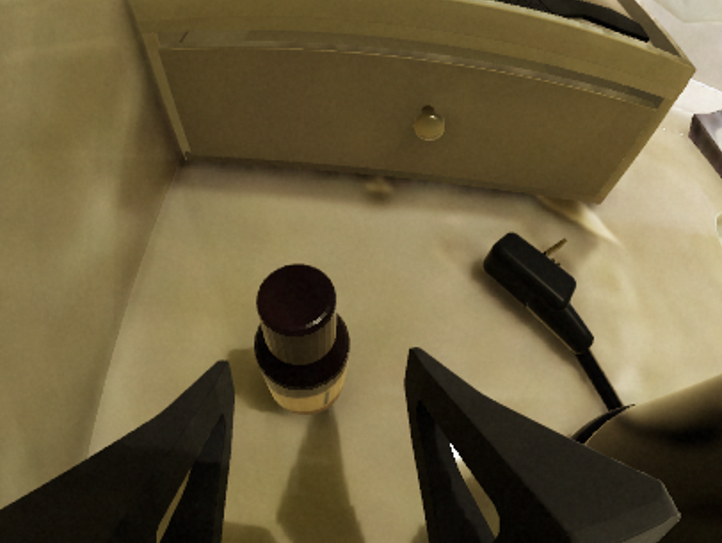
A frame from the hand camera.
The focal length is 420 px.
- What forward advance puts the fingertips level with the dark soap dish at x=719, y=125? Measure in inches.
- 7.0 inches.
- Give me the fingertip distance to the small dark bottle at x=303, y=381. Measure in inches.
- 0.6 inches.
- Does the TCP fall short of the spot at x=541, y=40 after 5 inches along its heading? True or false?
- False.
